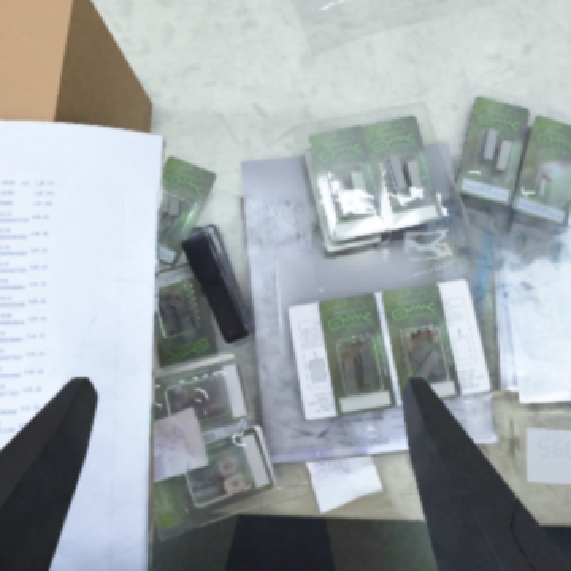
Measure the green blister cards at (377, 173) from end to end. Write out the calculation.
Real span ≈ 17.3 cm
Endpoints: (368, 111), (396, 288)
Apparent span = √((396 − 368)² + (288 − 111)²) = 179 px
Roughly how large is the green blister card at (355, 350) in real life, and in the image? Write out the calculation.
Real span ≈ 10.6 cm
Endpoints: (346, 296), (367, 412)
Apparent span = √((367 − 346)² + (412 − 296)²) = 118 px
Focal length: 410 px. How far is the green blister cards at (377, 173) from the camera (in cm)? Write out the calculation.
Depth = focal length × real span / apparent span = 410 × 17.3 / 179 = 39.6 cm
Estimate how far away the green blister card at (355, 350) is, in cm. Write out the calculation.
Depth = focal length × real span / apparent span = 410 × 10.6 / 118 = 36.8 cm
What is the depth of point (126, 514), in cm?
24.1
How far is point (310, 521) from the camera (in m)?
0.65
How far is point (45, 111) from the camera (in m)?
0.26
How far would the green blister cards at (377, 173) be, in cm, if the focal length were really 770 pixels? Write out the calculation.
Depth = focal length × real span / apparent span = 770 × 17.3 / 179 = 74.4 cm
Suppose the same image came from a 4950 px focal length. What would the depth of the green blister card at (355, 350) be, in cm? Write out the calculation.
Depth = focal length × real span / apparent span = 4950 × 10.6 / 118 = 444.7 cm
